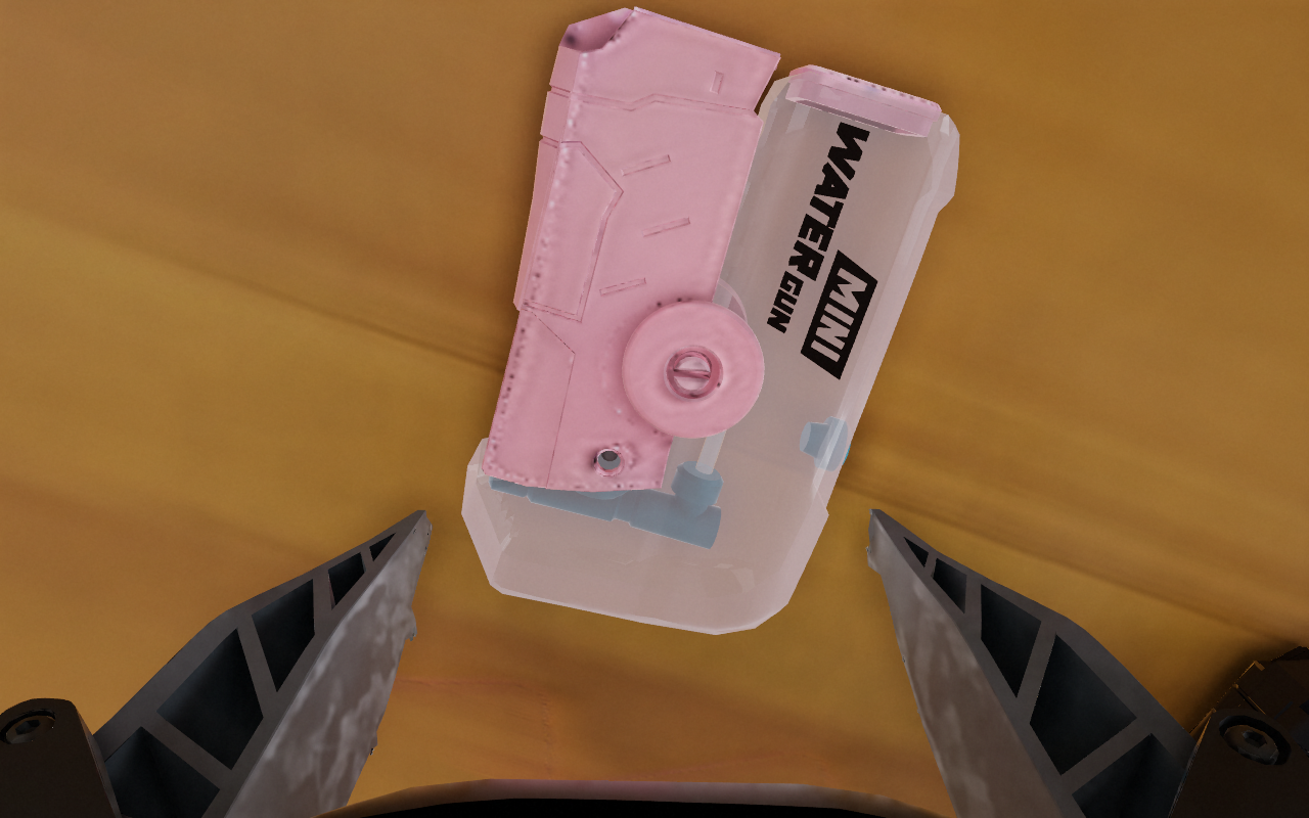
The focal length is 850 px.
Is the pink water gun seen at [687, 236]'s width under 0.07 metres?
Options: No | Yes
Yes
In the real world, how long is the pink water gun seen at [687, 236]?
Options: 0.050 metres | 0.028 metres | 0.162 metres | 0.090 metres
0.090 metres
Give the depth of the pink water gun seen at [687, 236] relative to the camera.
Options: 0.559 metres | 0.120 metres | 0.259 metres | 0.056 metres
0.120 metres
